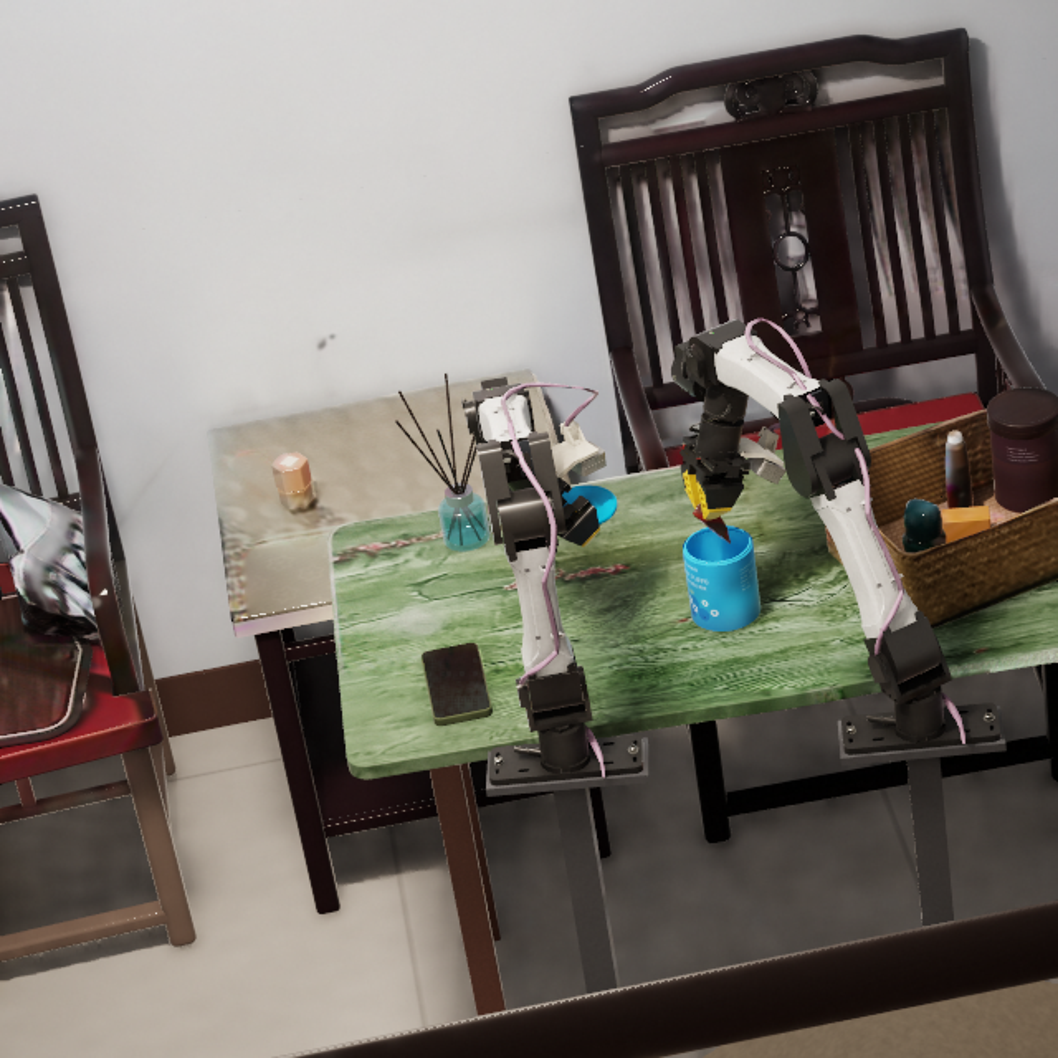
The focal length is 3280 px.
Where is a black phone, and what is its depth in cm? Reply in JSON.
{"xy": [471, 698], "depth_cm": 440.6}
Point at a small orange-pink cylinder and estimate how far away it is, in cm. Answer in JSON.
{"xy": [293, 486], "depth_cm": 514.1}
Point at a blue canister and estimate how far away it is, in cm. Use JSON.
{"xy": [719, 602], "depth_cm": 444.5}
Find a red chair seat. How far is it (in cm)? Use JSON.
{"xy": [129, 714], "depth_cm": 494.5}
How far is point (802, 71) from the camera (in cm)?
518.3
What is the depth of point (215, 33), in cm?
505.8
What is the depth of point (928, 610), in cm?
439.3
